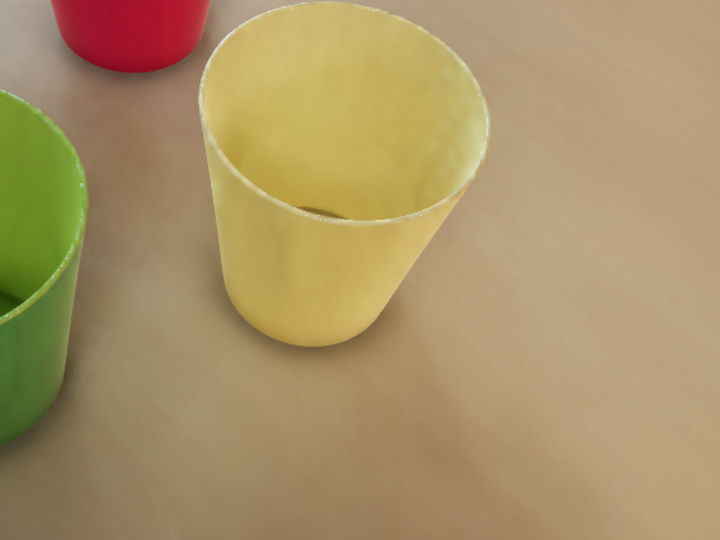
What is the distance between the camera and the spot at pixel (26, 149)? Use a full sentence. In camera coordinates, the spot at pixel (26, 149) has a depth of 9.8 inches.
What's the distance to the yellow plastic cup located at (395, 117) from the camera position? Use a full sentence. The yellow plastic cup located at (395, 117) appears at a camera distance of 11.7 inches.
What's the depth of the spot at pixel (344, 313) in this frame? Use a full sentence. The camera depth at the spot at pixel (344, 313) is 11.3 inches.
